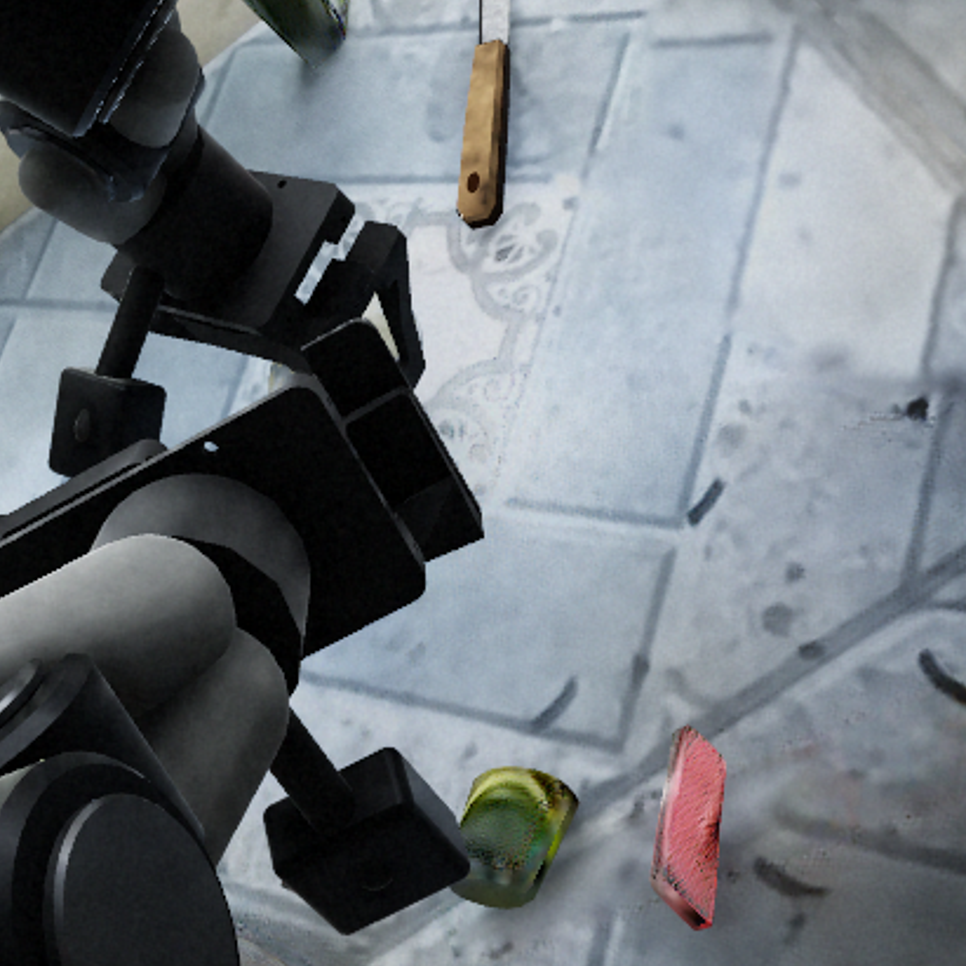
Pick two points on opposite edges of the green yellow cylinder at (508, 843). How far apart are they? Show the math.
True span ~ 5.4 cm
Edge pixels: (488, 907), (534, 768)
Span in the image = sqrt((534 - 488)**2 + (907 - 768)**2) = 146 px
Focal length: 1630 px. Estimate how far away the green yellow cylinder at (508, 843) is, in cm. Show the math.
Depth = focal length * true span / span in the image = 1630 * 5.4 / 146 = 60.3 cm
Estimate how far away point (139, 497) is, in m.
0.405
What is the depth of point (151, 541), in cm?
36.0
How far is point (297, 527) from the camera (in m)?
0.415
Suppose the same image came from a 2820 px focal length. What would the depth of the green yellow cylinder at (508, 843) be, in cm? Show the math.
Depth = focal length * true span / span in the image = 2820 * 5.4 / 146 = 104.3 cm
